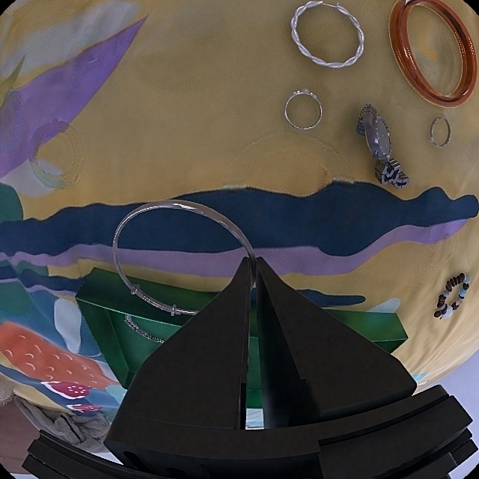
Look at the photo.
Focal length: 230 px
1. Q: lateral offset of the silver ring near column 303, row 90 from the end effector's fingertips. Reply in plain English.
The lateral offset of the silver ring near column 303, row 90 from the gripper fingertips is 1 inch right.
2. What direction, left or right, puts the gripper in line with the bead bracelet? Reply in plain English.
The bead bracelet is positioned to the gripper's right.
3. how far ahead along the gripper direction is the silver beaded jewellery
Reply in plain English.
Along where the gripper points, the separation between its tips and the silver beaded jewellery is 3 inches.
4. In the wrist camera image, what side-to-side and up-down translation aligns the tool tip with the silver beaded jewellery? Reply in plain English.
The in-plane displacement between the gripper axis and the silver beaded jewellery amounts to 4 inches left and 4 inches down.
5. How much should the hand move up or down, in its own frame, to line up with the silver ring near column 303, row 90? Reply in plain English.
Seen from the wrist camera, the silver ring near column 303, row 90 sits off the gripper axis vertically, at 3 inches up.
6. Along the gripper's pointing direction, how far is the fingertip plane from the bead bracelet? Reply in plain English.
To be level with the bead bracelet, the gripper must still advance 3 inches.
7. I'd like to know the vertical offset, gripper frame, from my fingers' line to the bead bracelet. Reply in plain English.
In the wrist view, the vertical jog that puts the tool tip in line with the bead bracelet is 4 inches down.
8. how far away is the silver ring near column 303, row 90 from the camera in this shot
Reply in plain English.
The camera sees the silver ring near column 303, row 90 at a depth of 3 inches.
